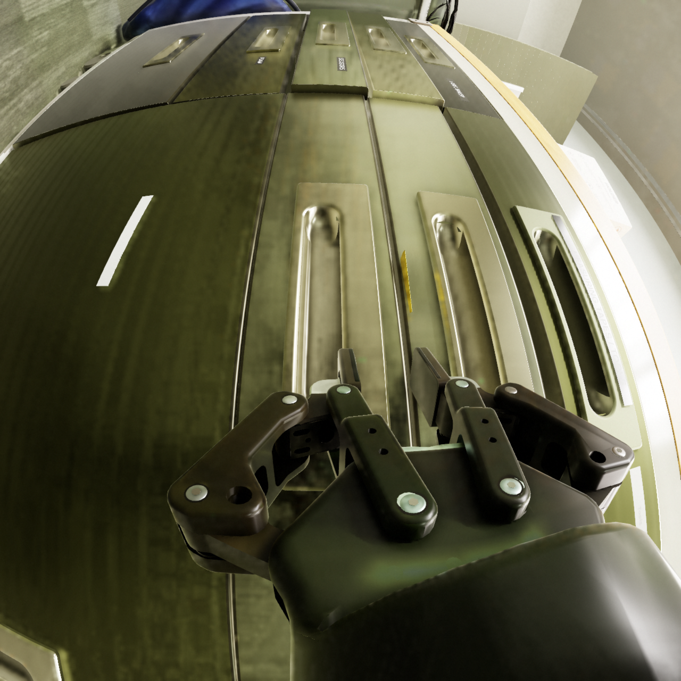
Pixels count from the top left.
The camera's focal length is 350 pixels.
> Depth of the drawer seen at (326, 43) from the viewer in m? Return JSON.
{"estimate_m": 0.394}
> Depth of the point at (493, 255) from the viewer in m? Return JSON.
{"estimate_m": 0.218}
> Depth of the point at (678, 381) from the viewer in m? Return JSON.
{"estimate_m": 0.191}
